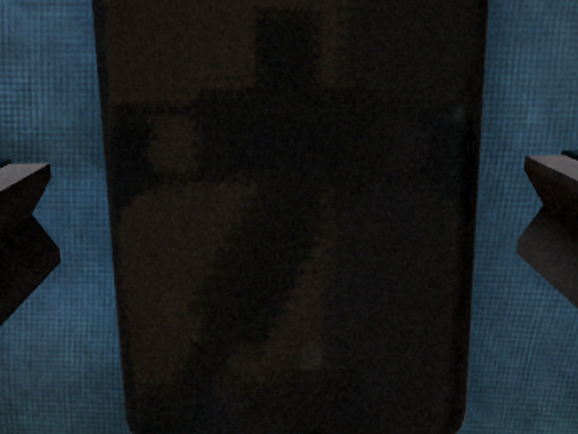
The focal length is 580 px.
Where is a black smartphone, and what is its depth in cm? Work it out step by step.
Position in the image: (302, 124)
Opposite edges: (103, 164), (480, 164)
Size in pixels = 480 - 103 = 377 px
Actual size ≈ 8.0 cm
Distance from the camera = focal length · actual size / size in pixels = 580 · 8.0 / 377 = 12.3 cm
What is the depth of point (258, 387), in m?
0.13
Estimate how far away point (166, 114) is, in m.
0.12
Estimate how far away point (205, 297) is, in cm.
12.8
